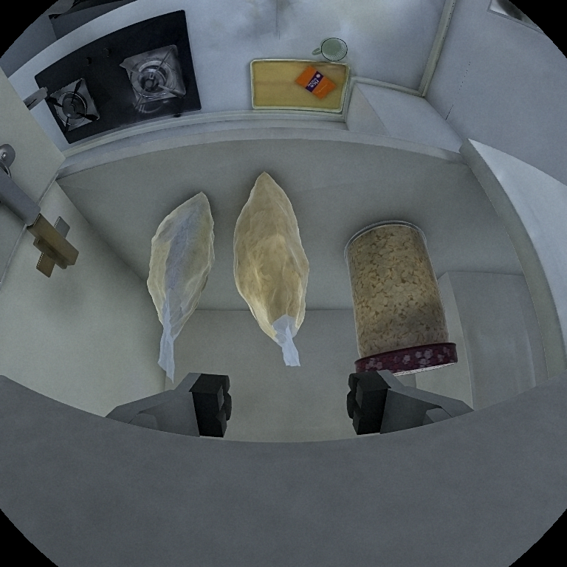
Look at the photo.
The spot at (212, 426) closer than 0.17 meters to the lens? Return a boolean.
true
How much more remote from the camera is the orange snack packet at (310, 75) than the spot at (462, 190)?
0.48 meters
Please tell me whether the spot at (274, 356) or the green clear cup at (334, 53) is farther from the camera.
the green clear cup at (334, 53)
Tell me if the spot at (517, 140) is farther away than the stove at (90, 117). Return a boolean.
false
